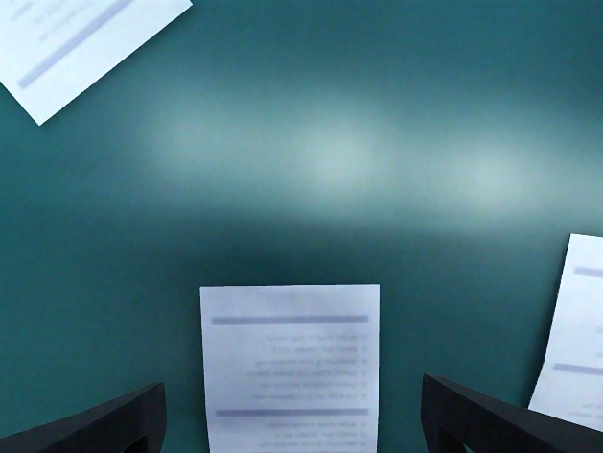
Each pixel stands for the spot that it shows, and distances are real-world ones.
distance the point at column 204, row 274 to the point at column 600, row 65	0.13 m
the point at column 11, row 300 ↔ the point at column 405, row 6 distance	0.15 m
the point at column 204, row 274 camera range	0.14 m
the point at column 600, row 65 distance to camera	0.13 m
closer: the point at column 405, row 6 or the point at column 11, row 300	the point at column 405, row 6
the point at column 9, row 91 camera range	0.13 m
